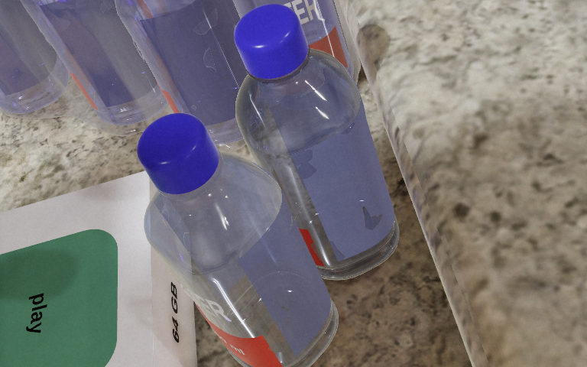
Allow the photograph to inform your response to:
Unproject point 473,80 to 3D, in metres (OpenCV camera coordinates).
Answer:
(0.086, -0.049, 0.395)

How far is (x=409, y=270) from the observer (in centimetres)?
48.0

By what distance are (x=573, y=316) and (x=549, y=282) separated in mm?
17

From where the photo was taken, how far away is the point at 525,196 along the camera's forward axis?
13.69 inches

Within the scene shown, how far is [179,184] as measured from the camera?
341 millimetres

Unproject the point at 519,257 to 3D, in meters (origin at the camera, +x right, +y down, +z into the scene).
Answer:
(0.091, 0.030, 0.331)

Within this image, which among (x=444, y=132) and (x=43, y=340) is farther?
(x=43, y=340)

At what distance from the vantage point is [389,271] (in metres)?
0.48

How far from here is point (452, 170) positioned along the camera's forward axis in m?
0.37

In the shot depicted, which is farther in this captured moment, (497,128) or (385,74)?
(385,74)

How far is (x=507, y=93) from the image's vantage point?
0.38 metres

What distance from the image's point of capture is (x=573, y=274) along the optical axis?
0.32 meters

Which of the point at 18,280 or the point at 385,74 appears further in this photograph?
the point at 18,280

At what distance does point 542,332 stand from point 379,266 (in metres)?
0.18

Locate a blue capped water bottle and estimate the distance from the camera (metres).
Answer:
(254, 260), 0.368 metres

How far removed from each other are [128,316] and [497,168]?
8.02 inches

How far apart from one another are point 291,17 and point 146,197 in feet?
0.54

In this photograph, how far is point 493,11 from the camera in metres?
0.42
